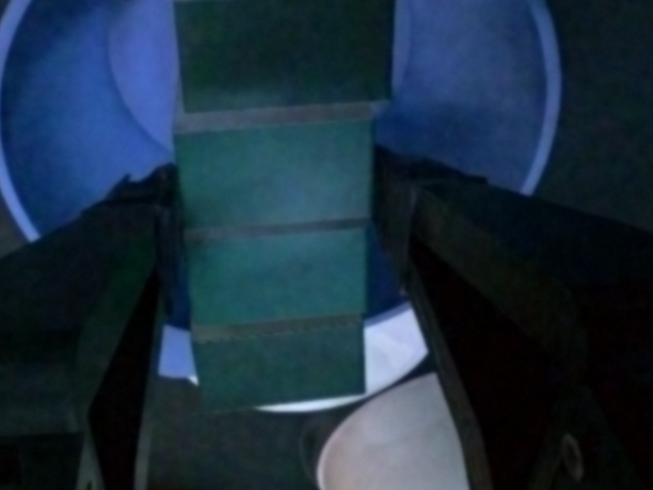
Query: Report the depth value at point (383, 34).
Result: Roughly 11.7cm from the viewpoint.
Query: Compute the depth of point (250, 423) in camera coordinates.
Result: It's 30.3cm away.
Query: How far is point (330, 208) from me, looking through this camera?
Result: About 13.4cm.
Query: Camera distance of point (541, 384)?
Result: Depth: 11.5cm.
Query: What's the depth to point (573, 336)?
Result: The depth is 8.0cm.
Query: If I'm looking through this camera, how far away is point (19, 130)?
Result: I'd say 15.2cm.
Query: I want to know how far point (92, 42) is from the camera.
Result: Roughly 17.5cm from the viewpoint.
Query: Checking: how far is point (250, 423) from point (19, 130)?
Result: Approximately 18.5cm.
